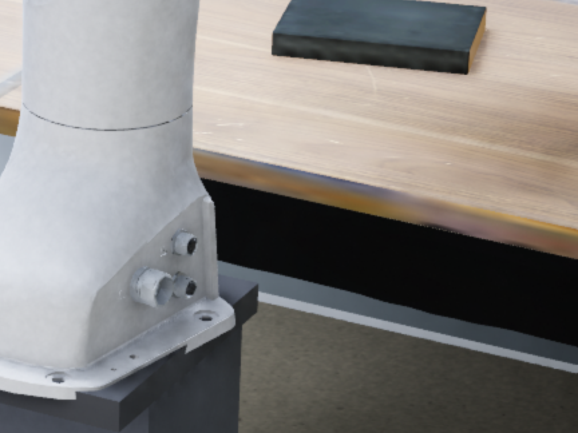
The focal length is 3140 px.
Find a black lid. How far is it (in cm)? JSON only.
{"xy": [340, 15], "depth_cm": 258.1}
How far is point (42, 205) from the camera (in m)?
1.97
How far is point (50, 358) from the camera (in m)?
1.95
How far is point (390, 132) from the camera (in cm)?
239.7
